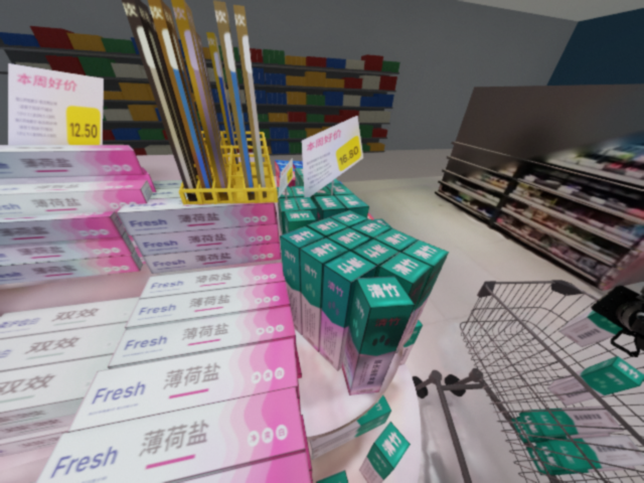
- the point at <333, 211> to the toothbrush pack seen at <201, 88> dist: 27.2 cm
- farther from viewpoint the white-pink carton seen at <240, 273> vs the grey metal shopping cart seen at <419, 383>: the grey metal shopping cart
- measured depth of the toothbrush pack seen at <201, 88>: 27.4 cm
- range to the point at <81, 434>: 21.0 cm
